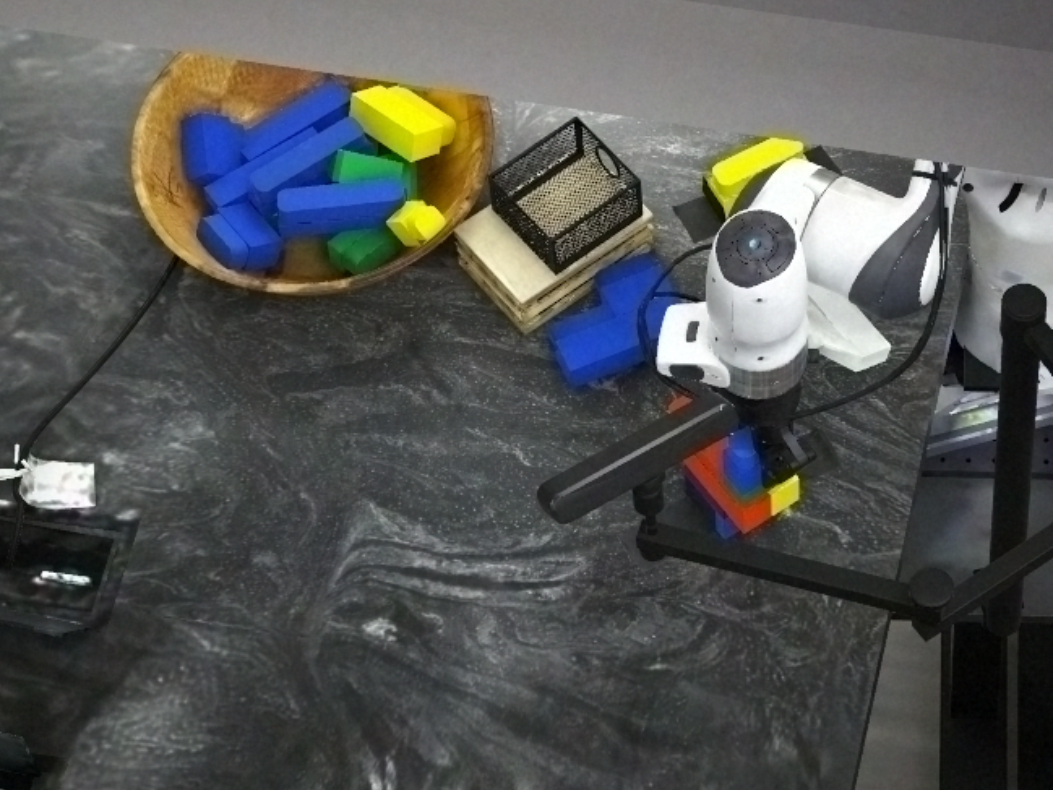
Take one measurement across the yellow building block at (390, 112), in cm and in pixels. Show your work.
True span ~ 10.2 cm
Edge pixels: (358, 91), (441, 146)
Span in pixels = sqrt((441 - 358)**2 + (146 - 91)**2) = 100 px
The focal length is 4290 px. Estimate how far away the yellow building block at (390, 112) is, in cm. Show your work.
Distance from the camera = focal length * true span / span in pixels = 4290 * 10.2 / 100 = 437.6 cm
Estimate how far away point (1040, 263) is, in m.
4.083
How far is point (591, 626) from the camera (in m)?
3.986
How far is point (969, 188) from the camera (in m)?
3.691
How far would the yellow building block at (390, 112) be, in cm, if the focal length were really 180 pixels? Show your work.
Distance from the camera = focal length * true span / span in pixels = 180 * 10.2 / 100 = 18.4 cm
